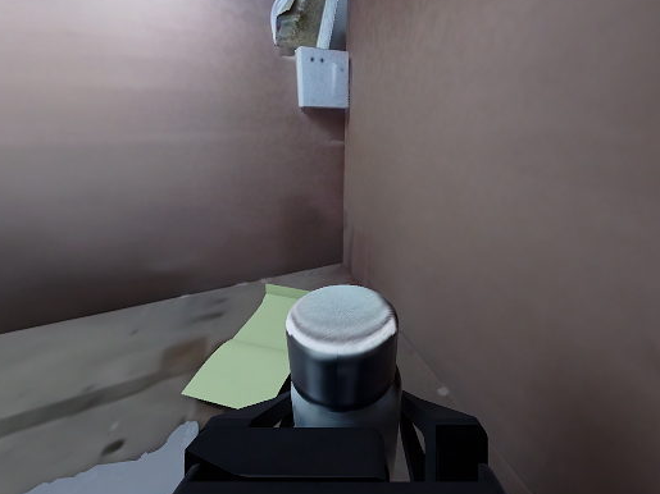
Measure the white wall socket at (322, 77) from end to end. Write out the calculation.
Physical span ~ 8.9 cm
Edges: (296, 77), (348, 77)
Span in pixels = 348 - 296 = 52 px
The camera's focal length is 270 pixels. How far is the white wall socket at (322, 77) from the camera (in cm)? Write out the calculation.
Distance = focal length * physical span / span in pixels = 270 * 8.9 / 52 = 46.2 cm
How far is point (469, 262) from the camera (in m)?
0.30
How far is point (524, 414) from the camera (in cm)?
26.2
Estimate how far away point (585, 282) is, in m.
0.20
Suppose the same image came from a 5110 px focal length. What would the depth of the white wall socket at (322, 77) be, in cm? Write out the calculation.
Distance = focal length * physical span / span in pixels = 5110 * 8.9 / 52 = 874.6 cm
